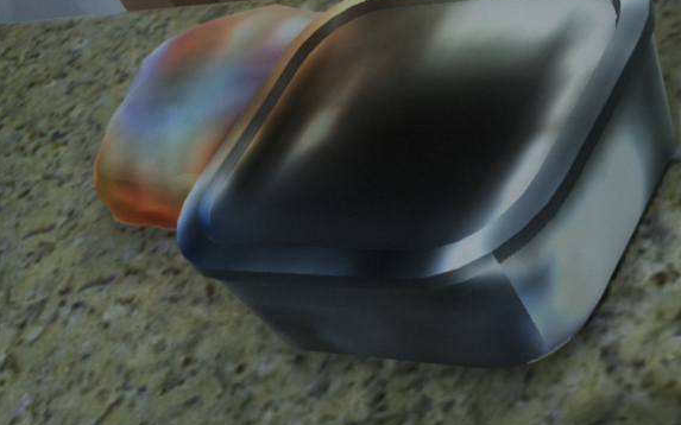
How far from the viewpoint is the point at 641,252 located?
0.553m

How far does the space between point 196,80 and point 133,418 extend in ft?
0.494

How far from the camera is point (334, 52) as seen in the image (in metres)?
0.631

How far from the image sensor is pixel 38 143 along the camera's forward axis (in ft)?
2.772

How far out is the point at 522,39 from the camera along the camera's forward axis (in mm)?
567

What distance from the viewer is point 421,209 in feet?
1.744

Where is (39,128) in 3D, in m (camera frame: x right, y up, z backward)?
(-0.154, 0.043, -0.855)

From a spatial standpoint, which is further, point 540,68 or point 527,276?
point 540,68

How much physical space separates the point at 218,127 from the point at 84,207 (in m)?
0.131

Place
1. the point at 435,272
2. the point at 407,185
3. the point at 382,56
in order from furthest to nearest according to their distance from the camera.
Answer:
the point at 382,56 > the point at 407,185 > the point at 435,272

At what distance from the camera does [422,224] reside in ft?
1.723

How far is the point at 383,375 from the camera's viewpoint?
582mm

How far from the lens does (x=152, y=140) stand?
2.281 feet

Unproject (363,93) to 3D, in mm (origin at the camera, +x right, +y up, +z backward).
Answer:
(8, 43, -601)

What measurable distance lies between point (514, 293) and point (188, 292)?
0.208 metres

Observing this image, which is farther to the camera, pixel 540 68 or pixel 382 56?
pixel 382 56

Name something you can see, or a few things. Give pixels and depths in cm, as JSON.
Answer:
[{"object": "metal food box", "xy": [429, 232], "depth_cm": 52.1}]

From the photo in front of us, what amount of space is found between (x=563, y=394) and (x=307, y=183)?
4.75 inches
